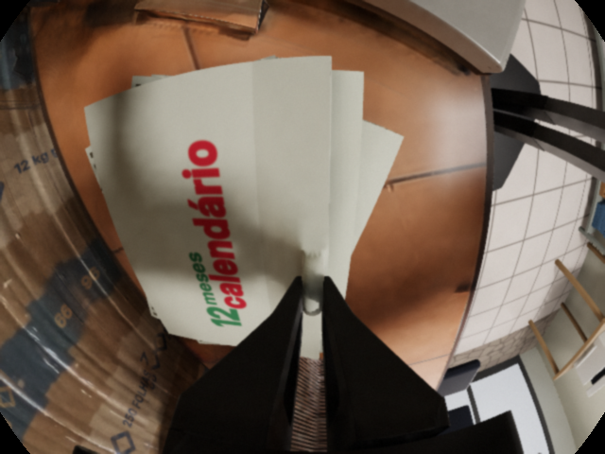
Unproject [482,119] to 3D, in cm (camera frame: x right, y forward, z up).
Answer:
(13.5, 13.6, 8.0)

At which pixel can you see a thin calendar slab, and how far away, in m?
[241,214], 0.117 m

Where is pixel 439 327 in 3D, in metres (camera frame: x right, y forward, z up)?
(0.172, 0.257, -0.127)

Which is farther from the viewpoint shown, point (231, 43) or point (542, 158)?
point (542, 158)

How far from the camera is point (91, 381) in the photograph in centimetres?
15.1

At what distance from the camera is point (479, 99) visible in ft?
0.421

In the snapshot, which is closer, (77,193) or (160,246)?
(160,246)

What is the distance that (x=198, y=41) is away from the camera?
12.3 cm

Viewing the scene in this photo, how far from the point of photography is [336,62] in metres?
0.130

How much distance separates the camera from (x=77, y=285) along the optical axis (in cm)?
18.4

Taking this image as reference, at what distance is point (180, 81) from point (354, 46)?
0.107 m

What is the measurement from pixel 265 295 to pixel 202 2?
0.188m

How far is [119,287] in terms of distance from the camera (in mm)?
245

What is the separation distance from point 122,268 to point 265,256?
0.235 meters

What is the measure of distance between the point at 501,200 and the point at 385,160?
60.63 inches

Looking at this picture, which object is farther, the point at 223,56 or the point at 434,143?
the point at 434,143

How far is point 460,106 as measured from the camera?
0.134 meters

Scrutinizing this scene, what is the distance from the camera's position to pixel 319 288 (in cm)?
9.6
